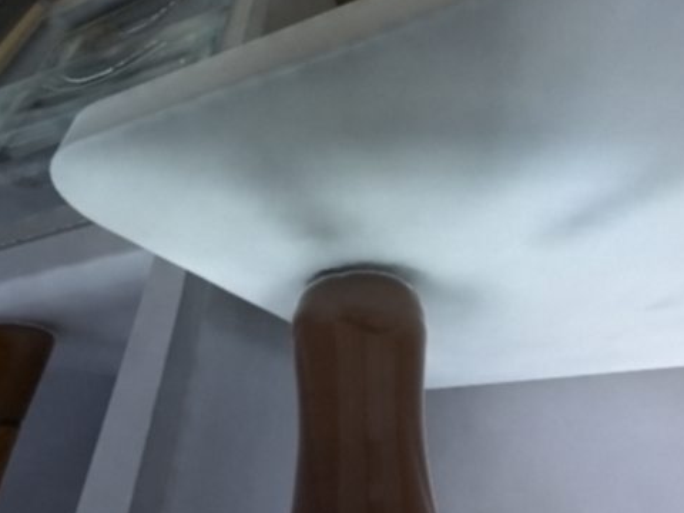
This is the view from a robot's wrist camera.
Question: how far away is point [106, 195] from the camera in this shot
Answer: 0.110 m

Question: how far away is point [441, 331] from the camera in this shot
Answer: 0.246 m

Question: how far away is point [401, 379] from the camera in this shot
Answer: 0.127 m

